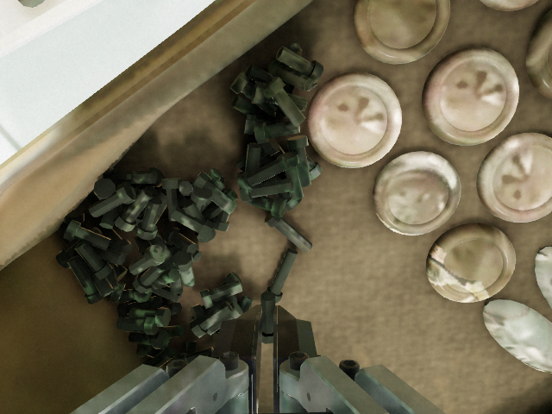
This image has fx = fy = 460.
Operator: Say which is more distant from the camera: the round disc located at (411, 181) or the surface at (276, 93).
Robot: The round disc located at (411, 181)
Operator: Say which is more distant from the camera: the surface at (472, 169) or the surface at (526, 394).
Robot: The surface at (526, 394)
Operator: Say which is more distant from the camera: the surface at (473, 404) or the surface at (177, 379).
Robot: The surface at (473, 404)
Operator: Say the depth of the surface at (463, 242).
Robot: 9.0 in
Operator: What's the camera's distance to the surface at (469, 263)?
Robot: 9.1 in
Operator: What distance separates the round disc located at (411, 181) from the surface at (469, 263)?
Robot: 2.1 in
